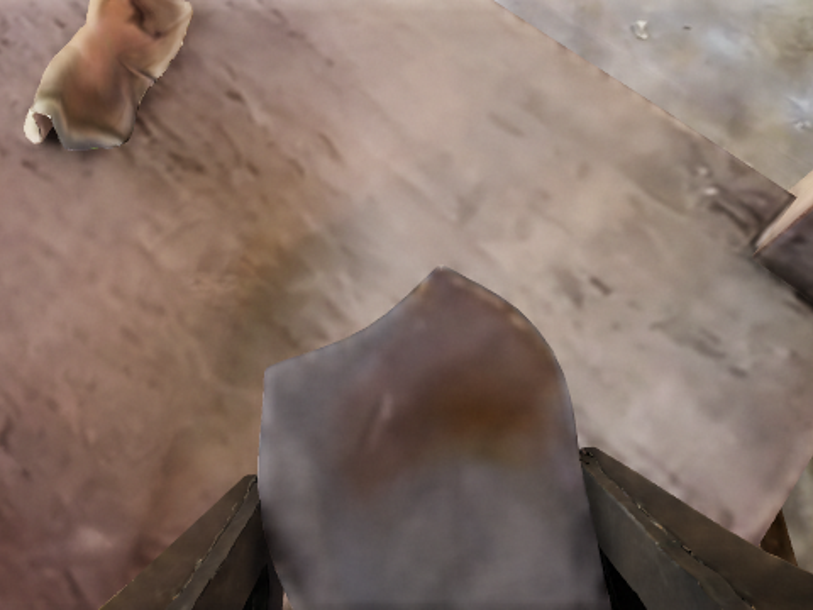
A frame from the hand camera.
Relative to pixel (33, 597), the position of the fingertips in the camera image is higher.
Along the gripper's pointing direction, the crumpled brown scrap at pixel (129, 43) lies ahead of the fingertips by 15 centimeters.
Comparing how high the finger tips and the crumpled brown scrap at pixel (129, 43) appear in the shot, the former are lower.
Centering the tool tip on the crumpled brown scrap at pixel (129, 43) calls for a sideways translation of 9 centimeters left.
